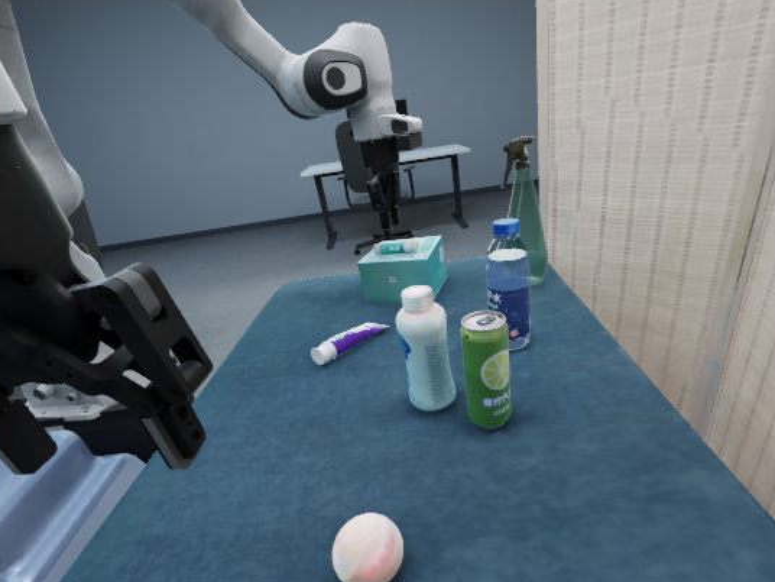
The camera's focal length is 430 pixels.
Q1. Could you tell me how long the green can at 480,387 is in the real world in centimetres? Number only.
A1. 14.7

Q2. Exceeds 3.4 cm in width: the green can at 480,387?
A2. yes

Q3. Camera distance of the toothpaste tube at 346,339 in centimetres? Number only.
A3. 78.0

Q4. Judging from the image, how far is the green can at 480,387 from the toothpaste tube at 346,339 in centimetres? Number only.
A4. 34.0

